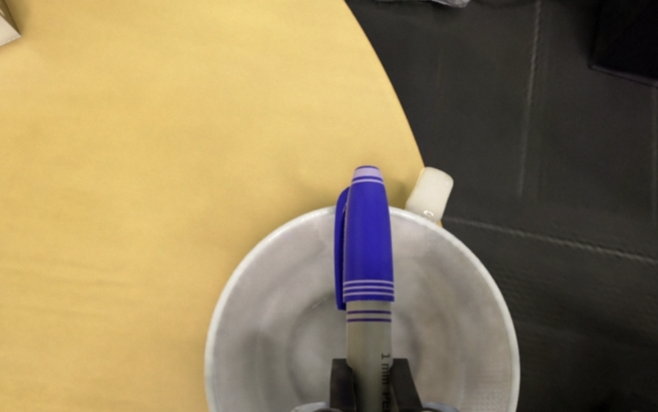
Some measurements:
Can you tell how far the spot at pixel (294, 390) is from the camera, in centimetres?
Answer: 26.5 centimetres.
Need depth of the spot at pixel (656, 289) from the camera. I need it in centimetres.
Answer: 101.0 centimetres.
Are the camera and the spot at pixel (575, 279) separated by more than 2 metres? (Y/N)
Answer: N.
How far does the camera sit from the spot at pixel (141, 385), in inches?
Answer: 10.8 inches.
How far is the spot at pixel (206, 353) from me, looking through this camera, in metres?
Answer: 0.193 metres.
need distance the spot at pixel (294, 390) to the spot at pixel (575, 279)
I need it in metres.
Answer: 0.912 metres.
